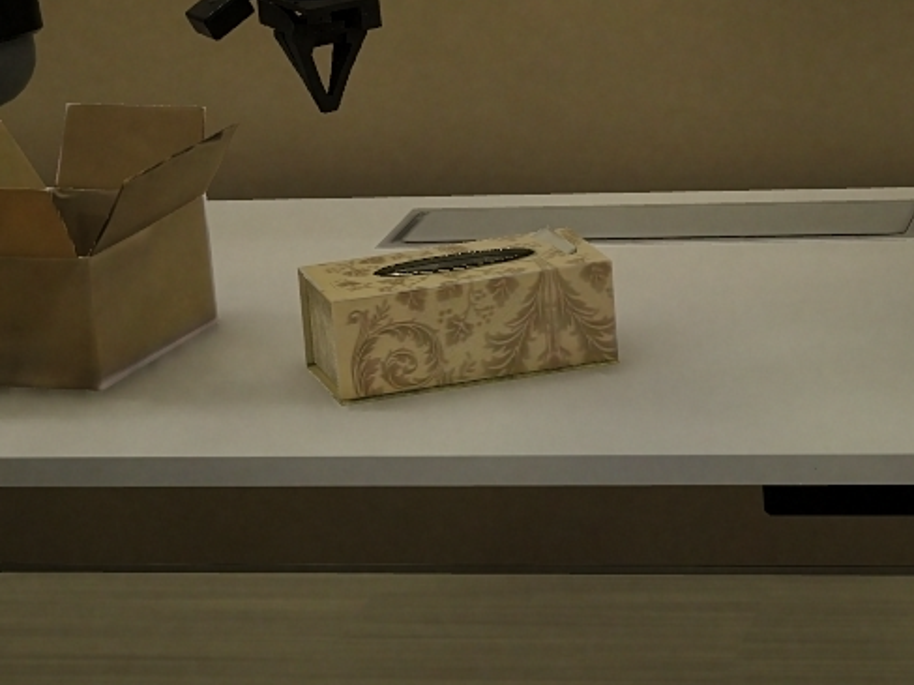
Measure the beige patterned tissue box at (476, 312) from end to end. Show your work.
Physical size ≈ 26.1 cm
Opposite edges: (303, 338), (613, 293)
Size in the image = √((613 − 303)² + (338 − 293)²) = 313 px
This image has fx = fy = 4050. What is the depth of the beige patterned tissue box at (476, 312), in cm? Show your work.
Distance = focal length × physical size / size in the image = 4050 × 26.1 / 313 = 337.7 cm
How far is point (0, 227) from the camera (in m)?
3.274
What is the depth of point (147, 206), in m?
3.326
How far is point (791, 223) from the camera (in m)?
3.665
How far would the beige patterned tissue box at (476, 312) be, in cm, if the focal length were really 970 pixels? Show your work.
Distance = focal length × physical size / size in the image = 970 × 26.1 / 313 = 80.9 cm
